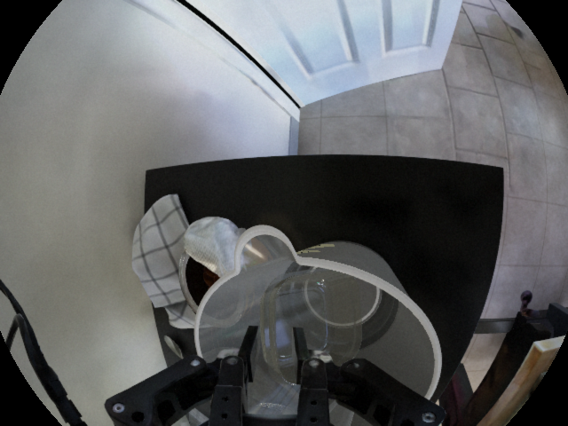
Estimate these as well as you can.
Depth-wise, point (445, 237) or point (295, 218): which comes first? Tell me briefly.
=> Between point (445, 237) and point (295, 218), the one more in the foreground is point (445, 237).
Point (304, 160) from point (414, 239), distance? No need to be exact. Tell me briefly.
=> The direct distance between point (304, 160) and point (414, 239) works out to 12 cm.
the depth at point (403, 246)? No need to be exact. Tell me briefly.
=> From the viewpoint of this photo, point (403, 246) is 16 cm away.
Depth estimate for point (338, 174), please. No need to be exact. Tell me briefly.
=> From where the picture was taken, point (338, 174) is about 19 cm away.
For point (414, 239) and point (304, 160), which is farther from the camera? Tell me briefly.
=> Of point (414, 239) and point (304, 160), the more distant from the viewpoint is point (304, 160).
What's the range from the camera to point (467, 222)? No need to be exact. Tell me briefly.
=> Seen from the camera, point (467, 222) lies at a depth of 14 cm.
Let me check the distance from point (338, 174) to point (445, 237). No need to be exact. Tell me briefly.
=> From point (338, 174) to point (445, 237) it is 11 cm.
